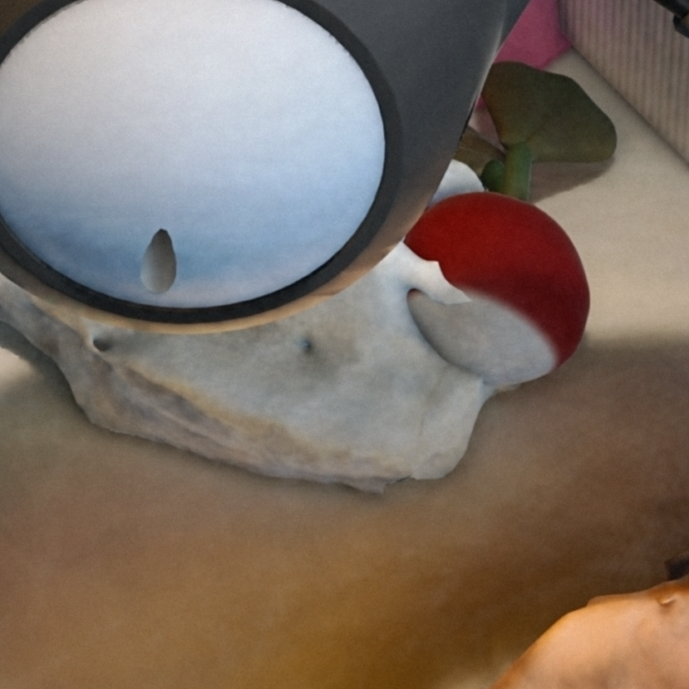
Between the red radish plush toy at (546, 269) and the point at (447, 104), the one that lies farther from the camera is the red radish plush toy at (546, 269).
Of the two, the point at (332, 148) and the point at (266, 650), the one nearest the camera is the point at (332, 148).
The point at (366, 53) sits 14.0 inches from the camera.
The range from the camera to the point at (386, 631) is 30.8 inches.
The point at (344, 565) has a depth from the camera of 31.6 inches.
